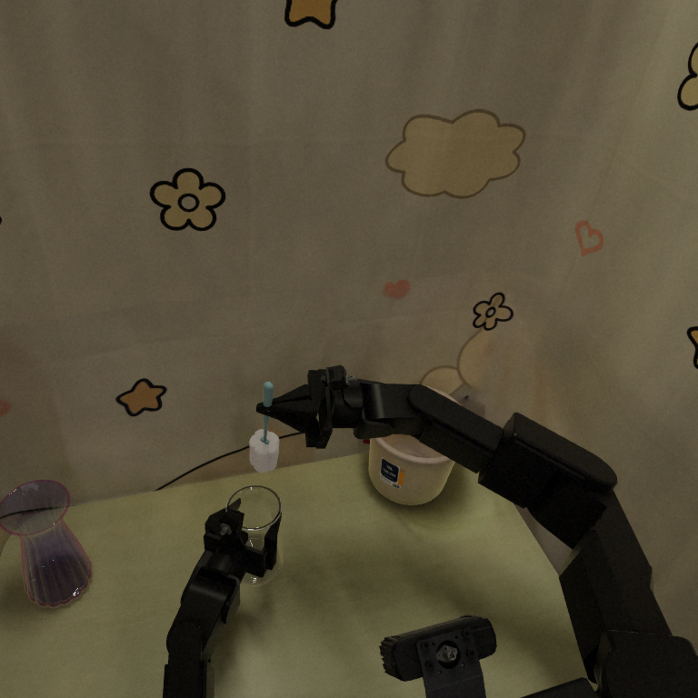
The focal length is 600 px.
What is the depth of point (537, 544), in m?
1.210
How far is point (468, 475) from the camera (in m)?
1.332
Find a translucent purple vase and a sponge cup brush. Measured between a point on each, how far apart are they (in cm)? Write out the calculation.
Translucent purple vase: at (57, 564), depth: about 96.7 cm
Sponge cup brush: at (268, 445), depth: about 95.0 cm
Difference in the image plane: about 39.5 cm
Depth difference = 96.7 - 95.0 = 1.7 cm
Total distance = sqrt(difference in the image plane^2 + depth difference^2) = sqrt(39.5^2 + 1.7^2) = 39.5 cm
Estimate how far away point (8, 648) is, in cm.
96.1
